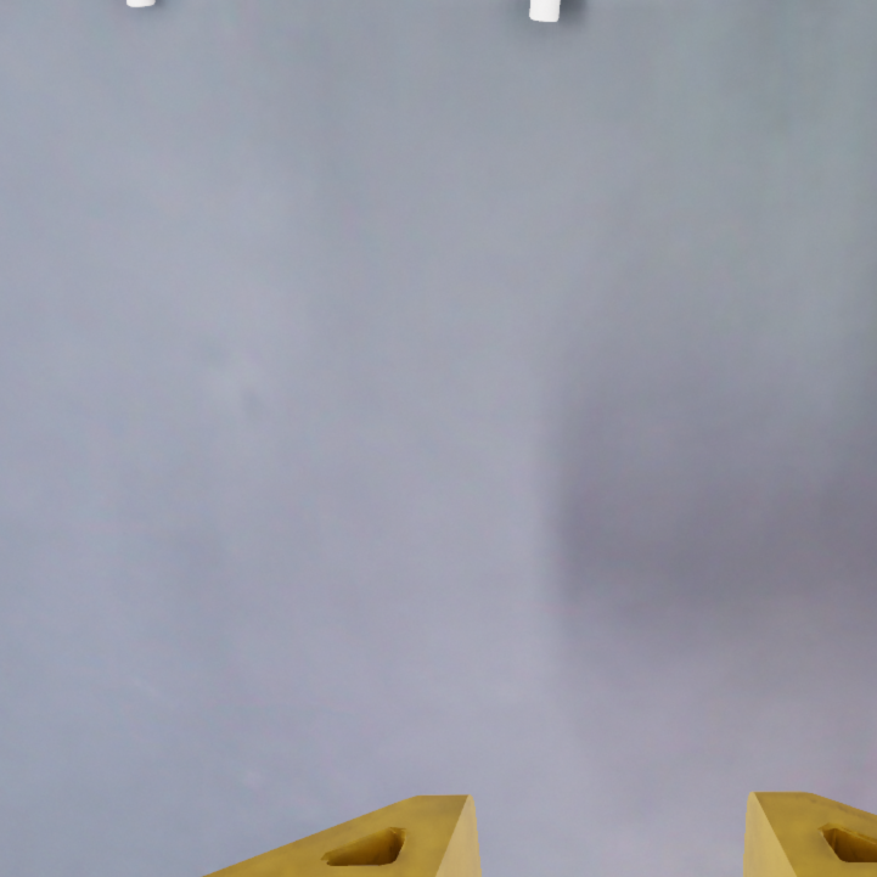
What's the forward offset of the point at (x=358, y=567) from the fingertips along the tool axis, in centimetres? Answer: 6.2 cm more.
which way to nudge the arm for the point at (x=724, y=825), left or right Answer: Right, that's it.
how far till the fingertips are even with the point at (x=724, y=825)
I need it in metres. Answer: 0.062 m from the fingertips.
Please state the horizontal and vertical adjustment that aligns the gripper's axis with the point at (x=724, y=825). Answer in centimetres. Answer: You'd move 2.2 cm right and 6.0 cm down.
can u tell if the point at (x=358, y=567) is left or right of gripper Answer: Left, as far as I can tell.
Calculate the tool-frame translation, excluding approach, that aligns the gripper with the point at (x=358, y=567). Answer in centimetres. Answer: Move 3.5 cm left and 1.2 cm down.
